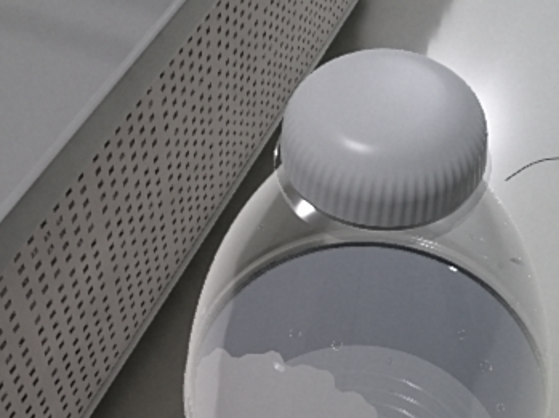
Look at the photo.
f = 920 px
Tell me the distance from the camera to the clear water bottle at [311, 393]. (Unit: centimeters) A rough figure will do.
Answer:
12 centimetres
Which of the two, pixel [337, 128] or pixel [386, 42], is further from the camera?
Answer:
pixel [386, 42]
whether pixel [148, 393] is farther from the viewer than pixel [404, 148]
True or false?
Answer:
true
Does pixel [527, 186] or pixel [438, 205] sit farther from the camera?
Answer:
pixel [527, 186]
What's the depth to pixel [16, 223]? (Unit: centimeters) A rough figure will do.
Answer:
21 centimetres
